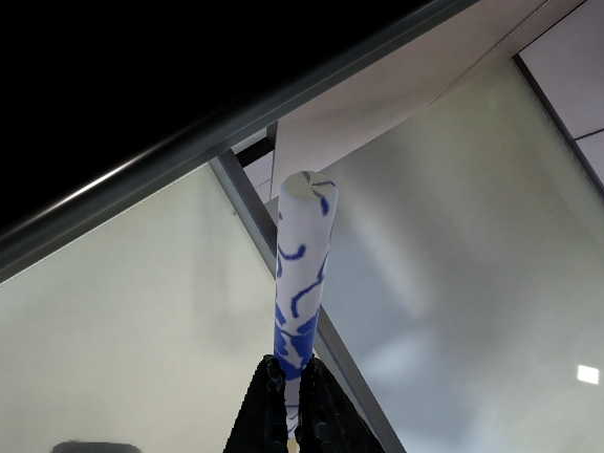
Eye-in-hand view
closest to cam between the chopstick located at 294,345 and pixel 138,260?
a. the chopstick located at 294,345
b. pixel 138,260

a

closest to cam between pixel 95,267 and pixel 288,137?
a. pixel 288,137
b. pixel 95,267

b

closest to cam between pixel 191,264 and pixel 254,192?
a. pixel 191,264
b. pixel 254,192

b

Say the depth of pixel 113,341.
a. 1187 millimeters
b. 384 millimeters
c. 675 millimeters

b

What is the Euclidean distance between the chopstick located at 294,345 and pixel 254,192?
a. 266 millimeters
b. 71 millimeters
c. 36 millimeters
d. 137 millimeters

a

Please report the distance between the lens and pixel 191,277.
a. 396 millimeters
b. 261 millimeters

a

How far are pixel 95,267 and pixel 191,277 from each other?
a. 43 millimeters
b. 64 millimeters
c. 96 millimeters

c

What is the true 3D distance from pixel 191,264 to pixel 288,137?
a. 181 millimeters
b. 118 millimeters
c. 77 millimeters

a

